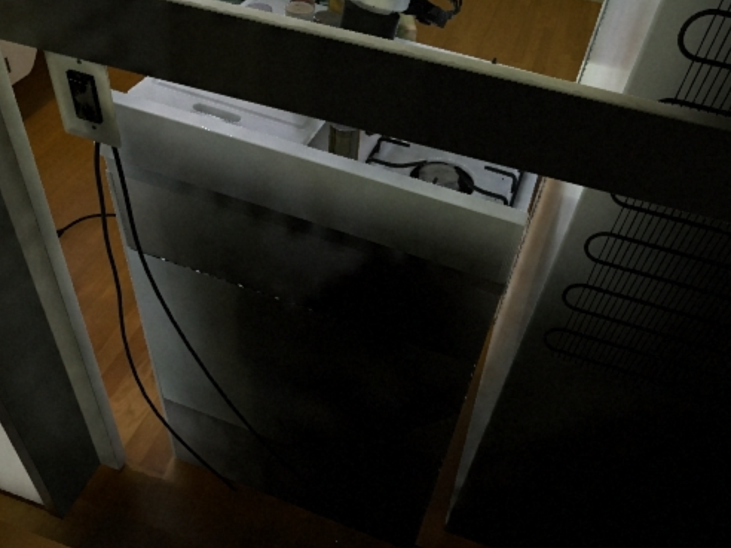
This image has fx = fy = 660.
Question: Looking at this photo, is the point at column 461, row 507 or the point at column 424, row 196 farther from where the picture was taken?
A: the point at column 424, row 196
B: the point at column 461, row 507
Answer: B: the point at column 461, row 507

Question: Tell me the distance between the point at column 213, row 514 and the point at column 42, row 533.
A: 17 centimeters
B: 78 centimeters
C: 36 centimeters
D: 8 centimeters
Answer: C: 36 centimeters

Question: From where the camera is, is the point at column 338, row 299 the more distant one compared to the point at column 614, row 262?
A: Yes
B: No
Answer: A: Yes

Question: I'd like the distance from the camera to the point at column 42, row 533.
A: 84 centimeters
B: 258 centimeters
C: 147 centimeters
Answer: C: 147 centimeters

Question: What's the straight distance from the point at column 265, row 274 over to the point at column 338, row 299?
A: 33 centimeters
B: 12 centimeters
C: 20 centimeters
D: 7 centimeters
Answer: B: 12 centimeters

